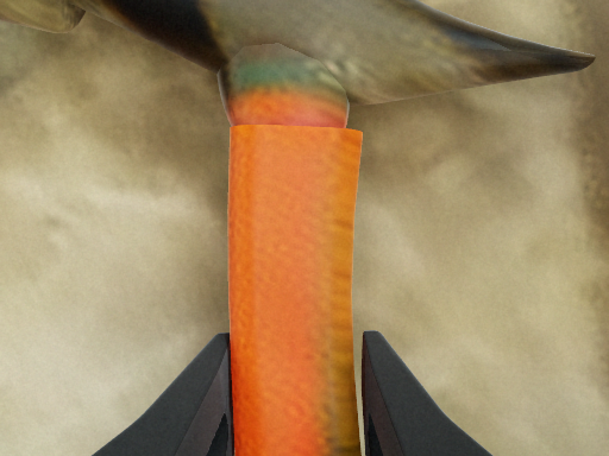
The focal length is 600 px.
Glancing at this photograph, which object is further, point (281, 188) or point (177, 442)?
point (281, 188)

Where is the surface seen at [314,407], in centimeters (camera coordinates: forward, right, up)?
(10.1, 0.2, -3.0)

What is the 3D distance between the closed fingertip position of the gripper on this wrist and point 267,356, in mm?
16

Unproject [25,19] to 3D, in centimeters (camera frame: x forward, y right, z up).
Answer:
(10.0, -4.7, 3.5)

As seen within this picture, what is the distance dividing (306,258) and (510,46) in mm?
52

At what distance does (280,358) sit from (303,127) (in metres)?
0.039

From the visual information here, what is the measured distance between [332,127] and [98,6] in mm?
44

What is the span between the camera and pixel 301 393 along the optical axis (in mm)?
101

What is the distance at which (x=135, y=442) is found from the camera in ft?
0.239

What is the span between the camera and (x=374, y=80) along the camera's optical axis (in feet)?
0.341

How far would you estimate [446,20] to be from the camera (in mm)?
105

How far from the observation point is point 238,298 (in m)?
0.101

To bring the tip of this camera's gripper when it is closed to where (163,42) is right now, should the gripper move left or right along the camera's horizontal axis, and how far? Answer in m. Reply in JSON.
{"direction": "left", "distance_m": 0.023}

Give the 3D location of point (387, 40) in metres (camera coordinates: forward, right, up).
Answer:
(0.101, 0.014, 0.032)

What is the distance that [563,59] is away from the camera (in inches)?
4.25

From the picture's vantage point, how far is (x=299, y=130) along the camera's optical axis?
100mm

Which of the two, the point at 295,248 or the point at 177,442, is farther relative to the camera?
the point at 295,248

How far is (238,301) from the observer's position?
0.101m

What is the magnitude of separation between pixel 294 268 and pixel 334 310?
10 mm

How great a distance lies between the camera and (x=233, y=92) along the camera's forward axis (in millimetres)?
102

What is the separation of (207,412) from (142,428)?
0.042ft

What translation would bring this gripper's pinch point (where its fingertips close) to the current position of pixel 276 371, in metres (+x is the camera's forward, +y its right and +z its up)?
(-0.015, -0.004, 0.001)

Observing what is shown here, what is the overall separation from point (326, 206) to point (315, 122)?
1.4cm
